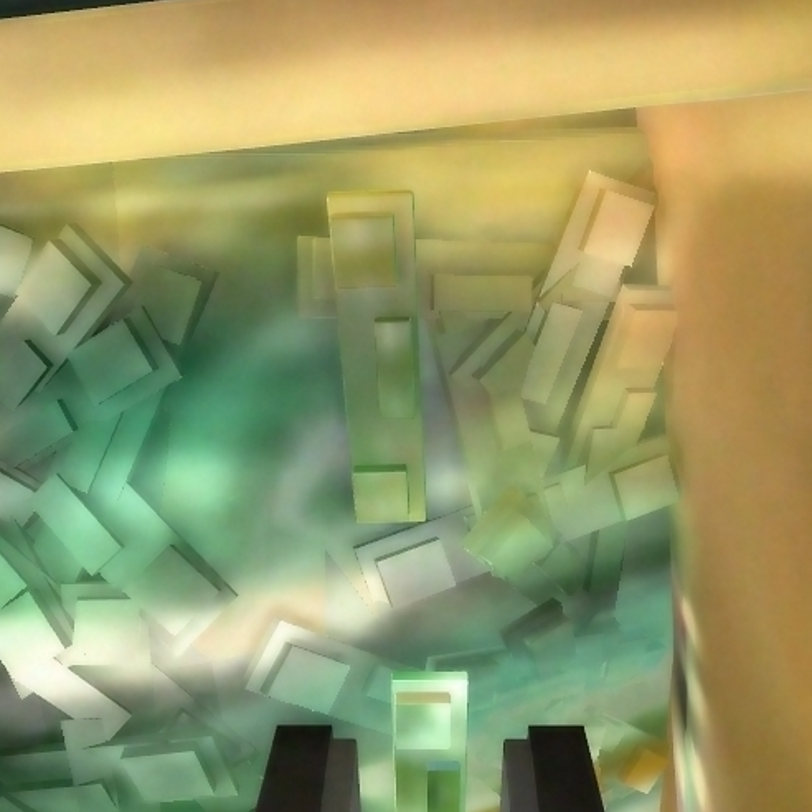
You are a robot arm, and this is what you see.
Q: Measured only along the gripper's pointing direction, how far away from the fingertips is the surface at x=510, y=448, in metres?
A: 0.019m
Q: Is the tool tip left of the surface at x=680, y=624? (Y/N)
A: Y
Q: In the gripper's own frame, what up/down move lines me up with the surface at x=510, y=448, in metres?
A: up by 0.042m
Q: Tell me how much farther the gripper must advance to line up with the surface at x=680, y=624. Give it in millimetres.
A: 28mm
